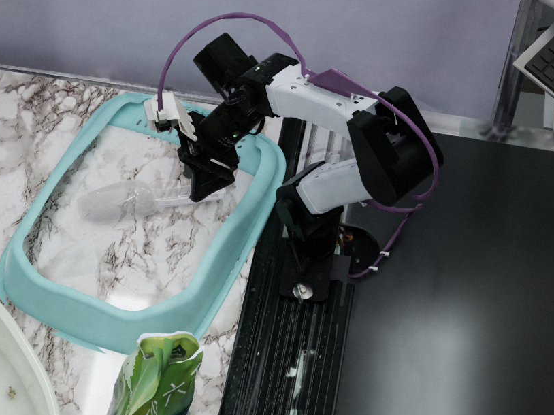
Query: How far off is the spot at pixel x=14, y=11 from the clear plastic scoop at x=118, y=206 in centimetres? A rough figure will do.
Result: about 39 centimetres
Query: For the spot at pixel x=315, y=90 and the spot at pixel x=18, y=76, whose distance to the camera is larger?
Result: the spot at pixel x=18, y=76
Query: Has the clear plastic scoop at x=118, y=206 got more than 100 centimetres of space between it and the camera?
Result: yes
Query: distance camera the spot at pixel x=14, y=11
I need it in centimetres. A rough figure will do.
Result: about 252 centimetres
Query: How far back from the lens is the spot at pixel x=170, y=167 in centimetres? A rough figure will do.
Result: about 246 centimetres
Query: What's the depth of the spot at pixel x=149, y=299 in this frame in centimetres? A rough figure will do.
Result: about 231 centimetres
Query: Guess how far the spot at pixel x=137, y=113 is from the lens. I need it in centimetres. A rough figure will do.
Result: about 251 centimetres
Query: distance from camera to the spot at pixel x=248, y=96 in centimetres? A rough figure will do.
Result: about 216 centimetres
